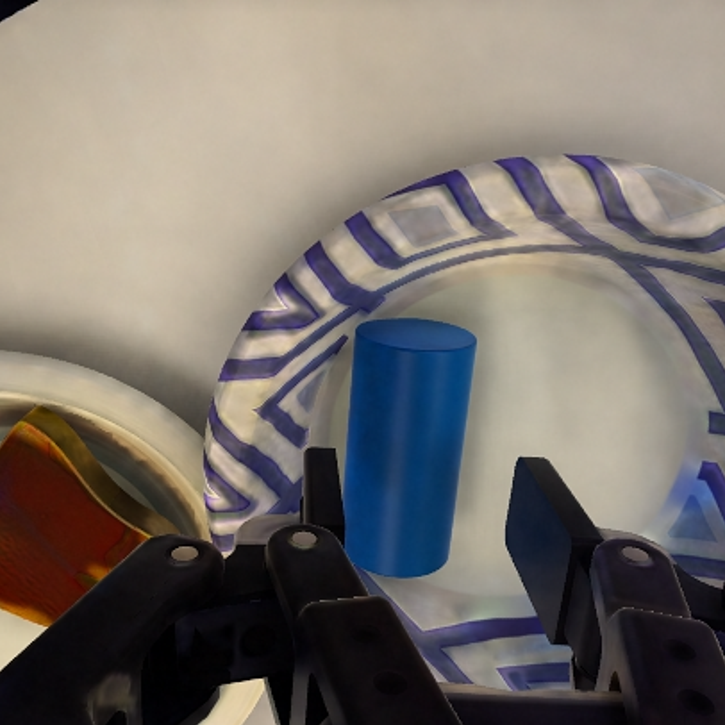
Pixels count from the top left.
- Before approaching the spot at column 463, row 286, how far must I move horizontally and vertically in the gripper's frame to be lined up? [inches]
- Right 0.6 inches / up 1.5 inches
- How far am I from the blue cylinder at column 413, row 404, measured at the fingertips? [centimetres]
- Roughly 2.0 centimetres
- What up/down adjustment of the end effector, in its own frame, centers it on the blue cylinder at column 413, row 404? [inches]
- Up 0.6 inches
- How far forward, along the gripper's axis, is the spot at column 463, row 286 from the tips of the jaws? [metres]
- Roughly 0.039 metres
